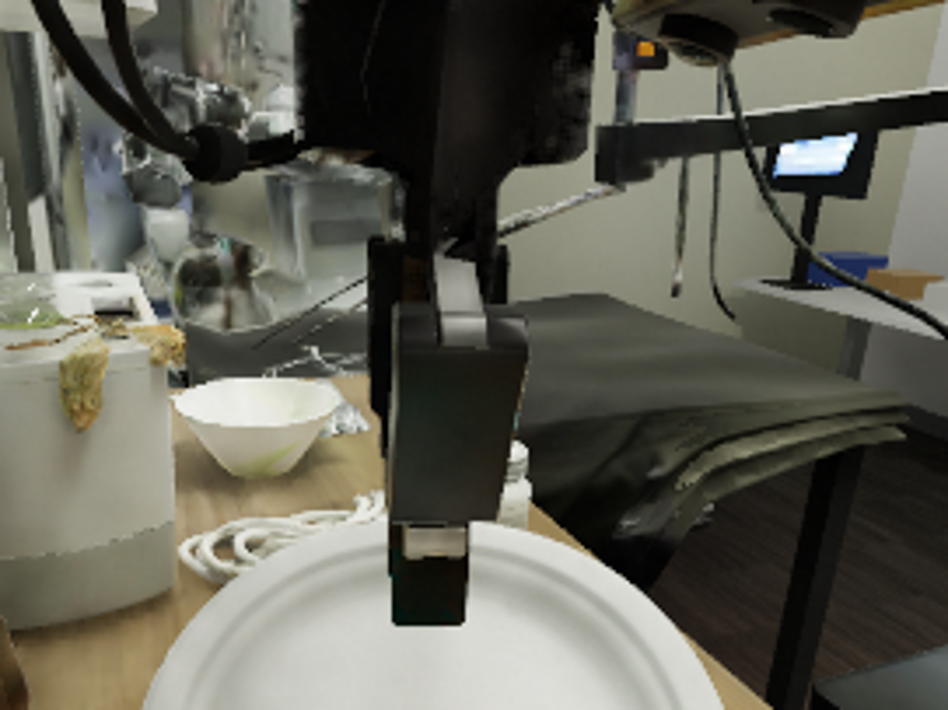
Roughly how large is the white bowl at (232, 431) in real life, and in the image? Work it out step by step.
Real size ≈ 9.2 cm
Edges: (192, 428), (321, 428)
Size in pixels = 321 - 192 = 129 px
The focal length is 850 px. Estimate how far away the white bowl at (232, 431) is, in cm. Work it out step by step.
Depth = focal length × real size / size in pixels = 850 × 9.2 / 129 = 60.6 cm
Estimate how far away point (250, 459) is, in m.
0.621
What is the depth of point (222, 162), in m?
0.204
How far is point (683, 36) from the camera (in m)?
0.232
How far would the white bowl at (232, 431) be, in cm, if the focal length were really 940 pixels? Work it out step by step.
Depth = focal length × real size / size in pixels = 940 × 9.2 / 129 = 67.0 cm
